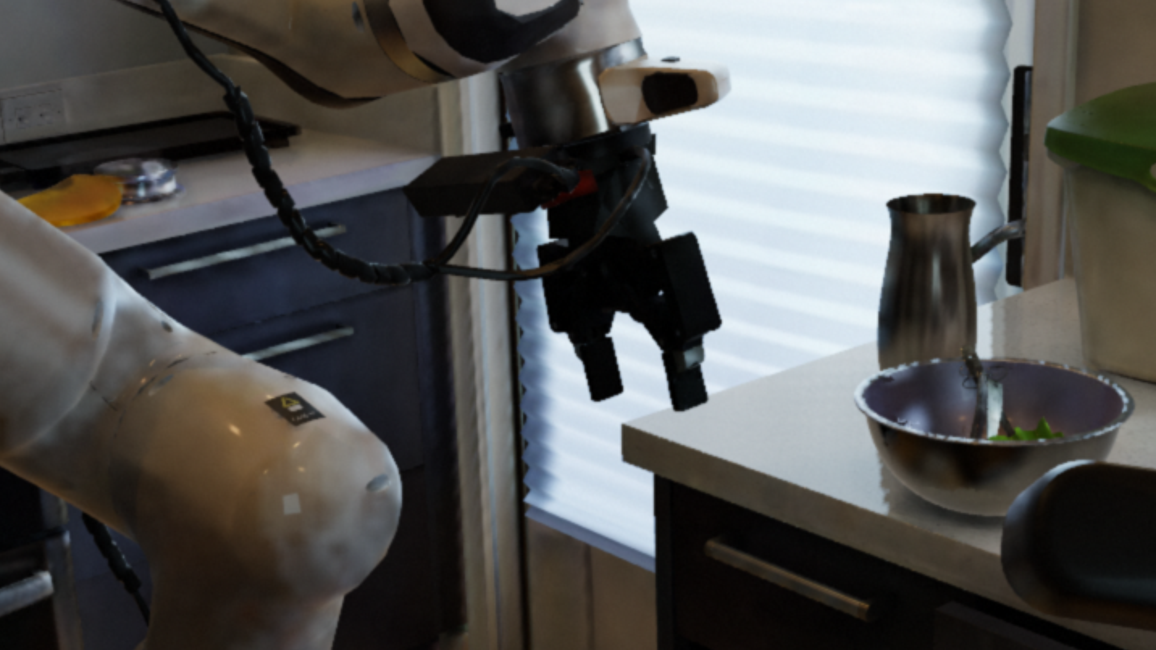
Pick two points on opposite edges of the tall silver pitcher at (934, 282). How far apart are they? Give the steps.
Physical size ~ 7.9 cm
Endpoints: (881, 282), (974, 282)
Apparent size = 974 - 881 = 93 px
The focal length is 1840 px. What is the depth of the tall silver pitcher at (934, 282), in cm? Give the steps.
Depth = focal length * physical size / apparent size = 1840 * 7.9 / 93 = 156.3 cm
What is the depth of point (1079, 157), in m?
1.57
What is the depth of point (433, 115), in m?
2.81
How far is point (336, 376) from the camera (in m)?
2.79
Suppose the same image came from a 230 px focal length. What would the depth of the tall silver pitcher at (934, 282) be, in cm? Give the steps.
Depth = focal length * physical size / apparent size = 230 * 7.9 / 93 = 19.5 cm
